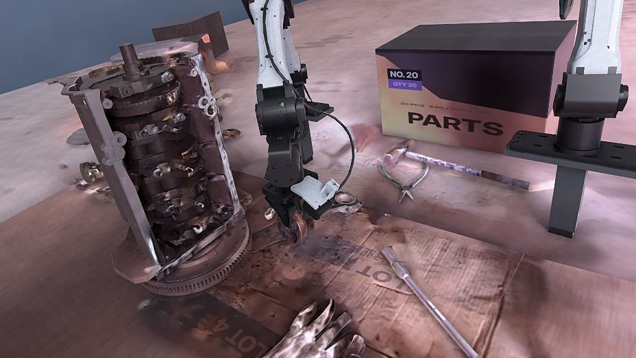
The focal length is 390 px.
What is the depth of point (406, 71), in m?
1.105
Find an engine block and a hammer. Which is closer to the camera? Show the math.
Engine block: at (162, 204), depth ≈ 74.8 cm
Hammer: at (405, 145), depth ≈ 110.3 cm
Comparison: 74.8 < 110.3
Closer to the camera: engine block
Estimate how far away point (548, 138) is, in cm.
71.9
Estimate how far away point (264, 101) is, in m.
0.679
